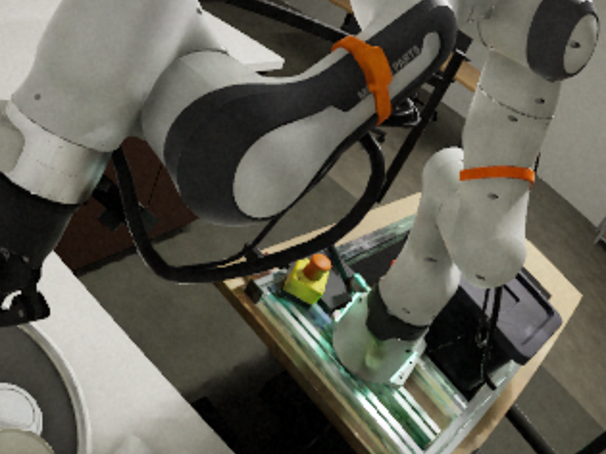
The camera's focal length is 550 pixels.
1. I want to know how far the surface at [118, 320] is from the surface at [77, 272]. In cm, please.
Somewhere around 25.9 cm.
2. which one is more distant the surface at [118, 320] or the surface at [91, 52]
Probably the surface at [118, 320].
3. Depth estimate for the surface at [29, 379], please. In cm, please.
Estimated at 60.1 cm.
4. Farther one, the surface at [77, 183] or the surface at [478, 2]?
The surface at [478, 2] is further away.
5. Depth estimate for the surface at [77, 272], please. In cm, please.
189.5 cm or so.
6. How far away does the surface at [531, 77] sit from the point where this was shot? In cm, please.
Estimated at 61.4 cm.
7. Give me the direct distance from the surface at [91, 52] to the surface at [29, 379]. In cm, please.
approx 46.8 cm
